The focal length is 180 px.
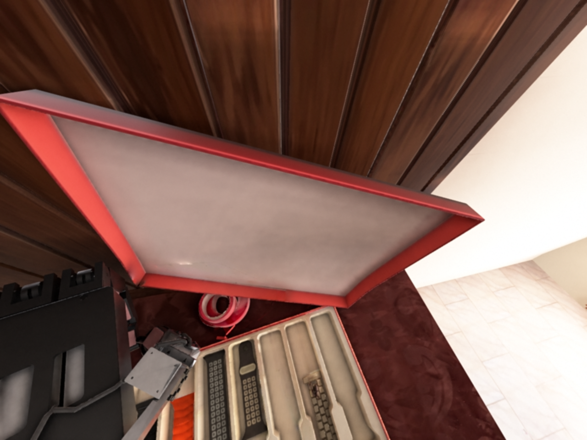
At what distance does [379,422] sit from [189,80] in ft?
1.347

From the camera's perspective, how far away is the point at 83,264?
247mm

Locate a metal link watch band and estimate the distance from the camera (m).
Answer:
[317, 394], 0.255 m

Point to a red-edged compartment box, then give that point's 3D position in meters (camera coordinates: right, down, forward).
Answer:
(287, 360), at (-0.010, 0.218, 0.279)

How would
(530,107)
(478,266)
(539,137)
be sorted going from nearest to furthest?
(530,107) < (539,137) < (478,266)

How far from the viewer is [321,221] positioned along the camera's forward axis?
0.186 meters

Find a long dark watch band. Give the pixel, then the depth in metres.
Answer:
[216, 371], 0.266 metres

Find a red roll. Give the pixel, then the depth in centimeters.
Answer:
[238,315], 28.0 centimeters

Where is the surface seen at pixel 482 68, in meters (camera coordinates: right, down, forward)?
(0.159, -0.128, 0.152)

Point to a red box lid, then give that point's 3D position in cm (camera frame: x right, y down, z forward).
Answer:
[234, 220], at (-6.0, 0.0, 18.5)

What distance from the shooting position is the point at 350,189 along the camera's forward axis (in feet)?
0.510

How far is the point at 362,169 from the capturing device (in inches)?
8.53

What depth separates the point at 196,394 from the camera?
24.2 centimetres

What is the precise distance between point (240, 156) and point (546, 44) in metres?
0.269

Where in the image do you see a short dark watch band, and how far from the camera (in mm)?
(256, 418), 240 mm

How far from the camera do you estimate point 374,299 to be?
341mm

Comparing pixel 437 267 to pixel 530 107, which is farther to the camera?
pixel 437 267

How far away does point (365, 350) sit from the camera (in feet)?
0.962

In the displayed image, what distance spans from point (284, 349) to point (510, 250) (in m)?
1.517

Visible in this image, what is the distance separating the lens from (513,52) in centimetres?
14.8

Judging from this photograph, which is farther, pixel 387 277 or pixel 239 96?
pixel 387 277

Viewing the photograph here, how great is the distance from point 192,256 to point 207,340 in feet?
0.518

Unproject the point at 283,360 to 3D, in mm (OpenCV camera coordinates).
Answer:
(-15, 217, 280)
